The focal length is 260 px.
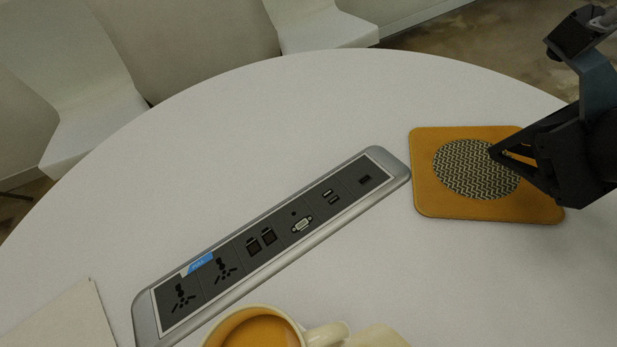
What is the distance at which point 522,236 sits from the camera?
28.0cm

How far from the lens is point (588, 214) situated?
0.281 metres

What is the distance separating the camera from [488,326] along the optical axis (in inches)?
9.41

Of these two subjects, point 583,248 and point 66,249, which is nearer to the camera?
point 583,248

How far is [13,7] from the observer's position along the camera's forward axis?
1.038 metres

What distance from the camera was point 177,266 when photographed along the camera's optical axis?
33.1 centimetres

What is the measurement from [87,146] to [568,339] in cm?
138.6

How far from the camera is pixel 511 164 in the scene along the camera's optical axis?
0.894 ft

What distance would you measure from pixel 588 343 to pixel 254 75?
618 mm

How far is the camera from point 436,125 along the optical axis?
397mm

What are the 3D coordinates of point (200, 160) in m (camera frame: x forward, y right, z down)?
(0.443, -0.182, -0.022)

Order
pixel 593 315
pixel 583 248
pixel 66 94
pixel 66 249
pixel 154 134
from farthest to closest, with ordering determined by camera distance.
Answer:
pixel 66 94
pixel 154 134
pixel 66 249
pixel 583 248
pixel 593 315

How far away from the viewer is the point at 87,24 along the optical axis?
114.5 cm

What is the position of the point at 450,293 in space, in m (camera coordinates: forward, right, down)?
(0.260, 0.141, 0.119)

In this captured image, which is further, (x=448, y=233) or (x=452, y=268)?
(x=448, y=233)

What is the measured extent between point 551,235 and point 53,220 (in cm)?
67.9

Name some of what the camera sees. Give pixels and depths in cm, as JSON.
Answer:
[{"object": "cream rectangular sheet", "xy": [83, 296], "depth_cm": 32.6}, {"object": "table power strip", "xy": [213, 283], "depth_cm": 30.5}]

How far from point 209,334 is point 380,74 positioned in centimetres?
48.2
